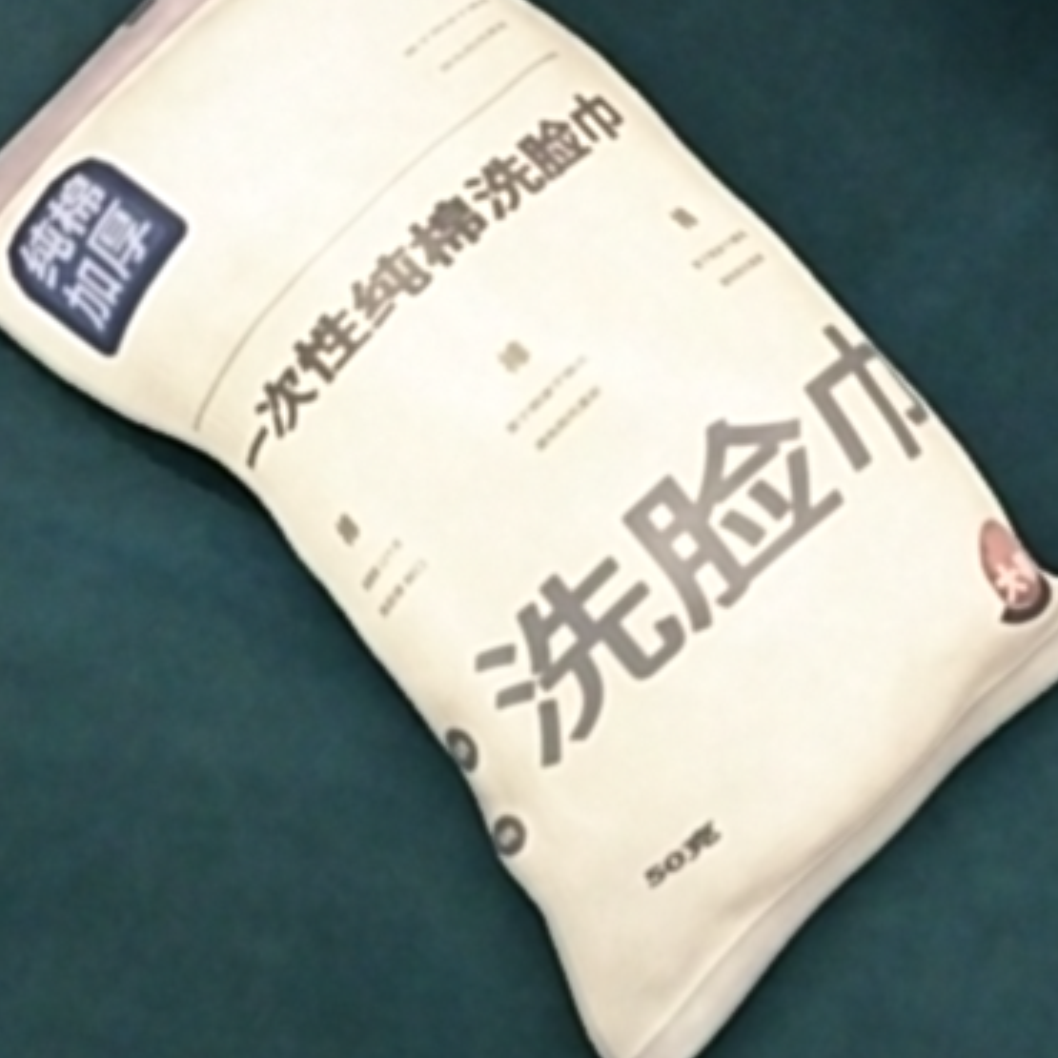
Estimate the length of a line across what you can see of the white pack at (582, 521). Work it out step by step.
Actual size: about 18.8 cm
Edges: (125, 21), (880, 848)
Size in pixels = sqrt((880 - 125)^2 + (848 - 21)^2) = 1120 px
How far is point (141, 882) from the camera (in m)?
0.223
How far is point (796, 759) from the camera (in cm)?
19.5
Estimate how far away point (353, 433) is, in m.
0.196
